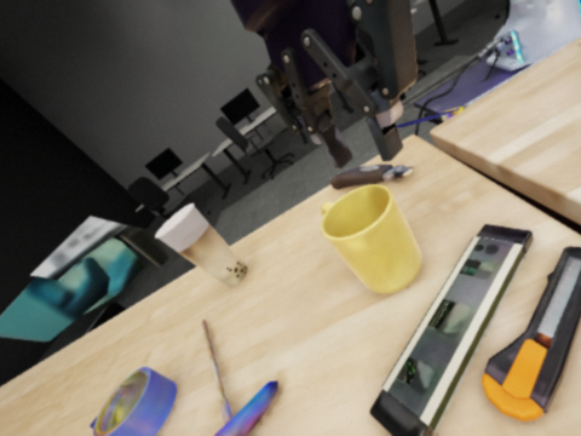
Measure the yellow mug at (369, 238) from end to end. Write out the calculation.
Physical size ~ 12.7 cm
Edge pixels: (347, 193), (396, 291)
Size in pixels = sqrt((396 - 347)**2 + (291 - 193)**2) = 110 px
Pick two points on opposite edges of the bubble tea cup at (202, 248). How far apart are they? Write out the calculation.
Physical size ~ 17.4 cm
Edge pixels: (170, 216), (238, 284)
Size in pixels = sqrt((238 - 170)**2 + (284 - 216)**2) = 96 px
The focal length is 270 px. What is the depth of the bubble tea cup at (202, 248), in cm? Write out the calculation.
Distance from the camera = focal length * physical size / size in pixels = 270 * 17.4 / 96 = 48.9 cm
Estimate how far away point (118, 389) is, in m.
0.395
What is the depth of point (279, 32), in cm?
19.3
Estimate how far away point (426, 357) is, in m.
0.229
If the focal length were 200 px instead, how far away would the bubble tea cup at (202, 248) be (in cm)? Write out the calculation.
Distance from the camera = focal length * physical size / size in pixels = 200 * 17.4 / 96 = 36.2 cm
